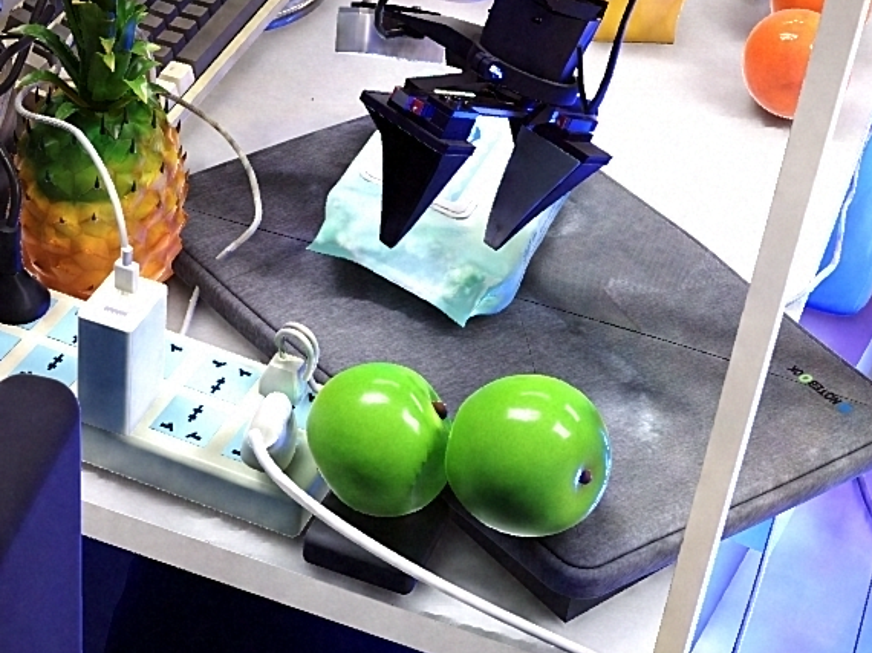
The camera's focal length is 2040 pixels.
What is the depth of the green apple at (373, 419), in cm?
102.0
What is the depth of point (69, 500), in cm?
86.9
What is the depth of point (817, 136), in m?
0.76
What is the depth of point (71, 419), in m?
0.85
